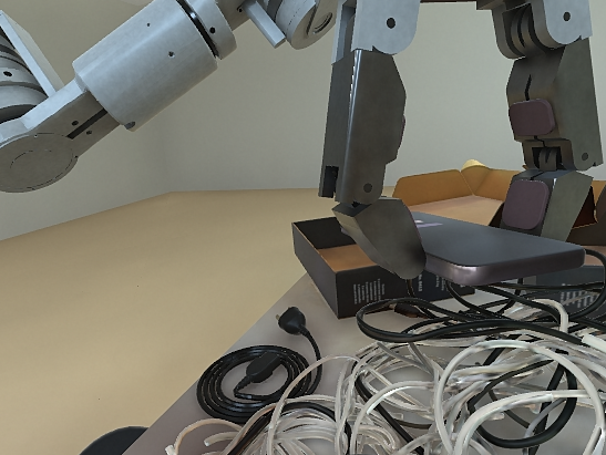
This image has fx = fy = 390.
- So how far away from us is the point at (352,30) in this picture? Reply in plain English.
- 20.1 cm from the camera.
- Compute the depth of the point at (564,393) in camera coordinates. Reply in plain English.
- I'd estimate 27.7 cm.
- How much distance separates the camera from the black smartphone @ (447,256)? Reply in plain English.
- Roughly 21.5 cm.
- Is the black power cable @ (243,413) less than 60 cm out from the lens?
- Yes.
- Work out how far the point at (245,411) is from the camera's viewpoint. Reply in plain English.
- The depth is 41.7 cm.
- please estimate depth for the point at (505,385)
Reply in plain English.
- The point at (505,385) sits about 33.1 cm away.
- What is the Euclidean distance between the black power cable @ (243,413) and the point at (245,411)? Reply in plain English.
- Somewhere around 0.5 cm.
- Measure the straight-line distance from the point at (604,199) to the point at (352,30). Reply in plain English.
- It comes to 64.4 cm.
